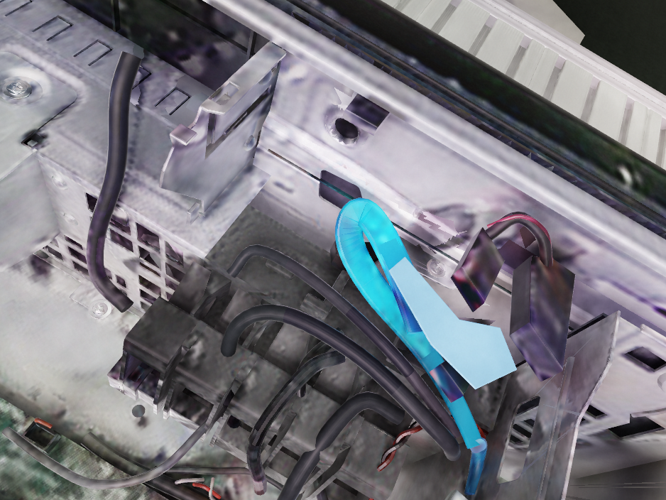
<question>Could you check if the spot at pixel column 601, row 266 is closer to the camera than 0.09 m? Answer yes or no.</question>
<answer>no</answer>
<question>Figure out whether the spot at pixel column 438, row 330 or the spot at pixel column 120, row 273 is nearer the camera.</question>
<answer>the spot at pixel column 438, row 330</answer>
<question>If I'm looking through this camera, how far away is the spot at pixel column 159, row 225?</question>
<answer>about 0.185 m</answer>
